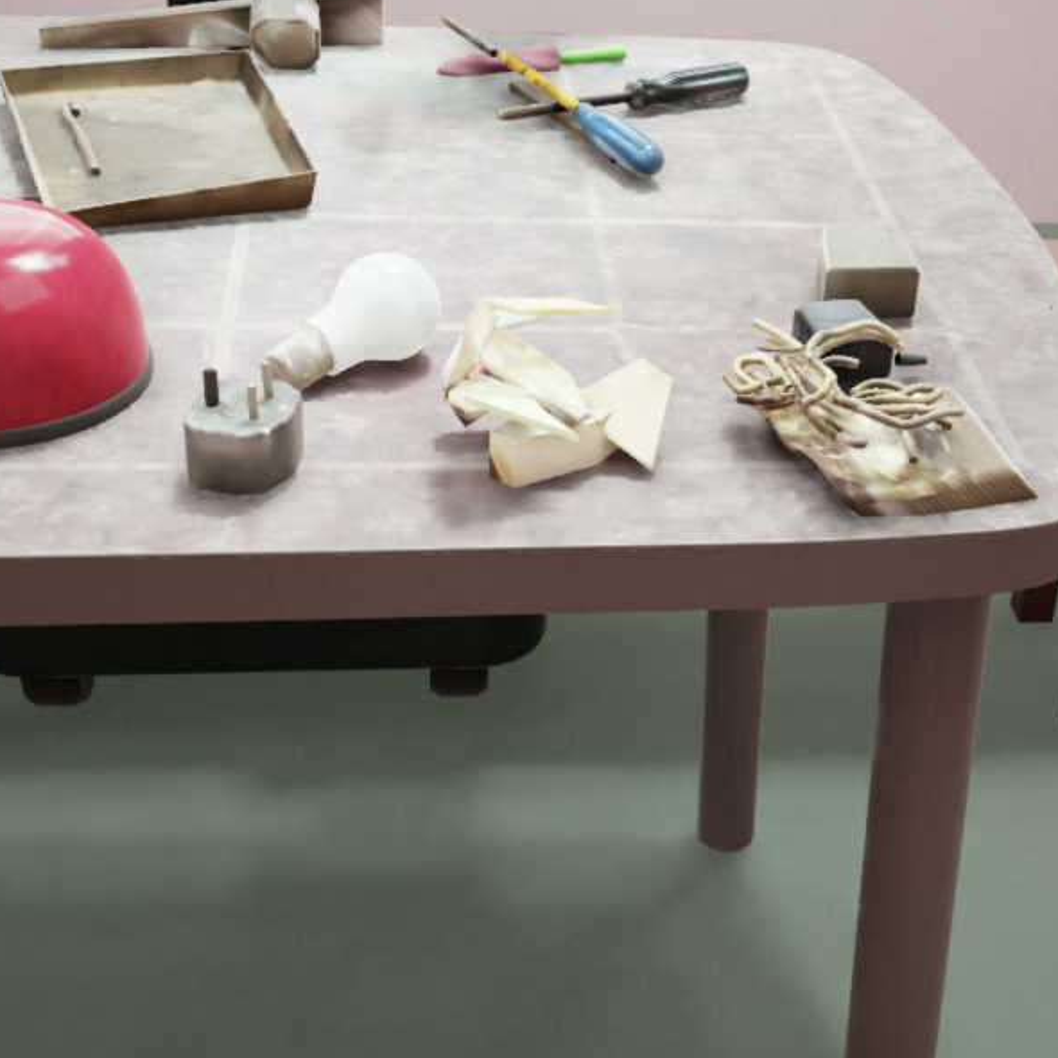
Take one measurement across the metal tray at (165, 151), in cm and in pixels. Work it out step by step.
Physical span ≈ 17.0 cm
Opposite edges: (23, 150), (292, 128)
Span in the image = √((292 - 23)² + (150 - 128)²) = 270 px
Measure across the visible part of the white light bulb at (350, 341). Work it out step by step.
Physical span ≈ 8.7 cm
Opposite edges: (306, 387), (423, 269)
Span in the image = √((423 - 306)² + (387 - 269)²) = 166 px
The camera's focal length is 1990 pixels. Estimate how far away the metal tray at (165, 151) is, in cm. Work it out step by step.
Distance = focal length × physical span / span in the image = 1990 × 17.0 / 270 = 125.3 cm
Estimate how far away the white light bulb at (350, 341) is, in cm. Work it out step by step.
Distance = focal length × physical span / span in the image = 1990 × 8.7 / 166 = 104.3 cm
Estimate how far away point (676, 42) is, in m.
1.551
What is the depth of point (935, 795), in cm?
108.5
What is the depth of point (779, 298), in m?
1.154
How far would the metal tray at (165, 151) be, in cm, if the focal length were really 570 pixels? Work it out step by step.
Distance = focal length × physical span / span in the image = 570 × 17.0 / 270 = 35.9 cm
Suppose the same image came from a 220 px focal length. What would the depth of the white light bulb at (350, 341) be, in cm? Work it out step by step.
Distance = focal length × physical span / span in the image = 220 × 8.7 / 166 = 11.5 cm
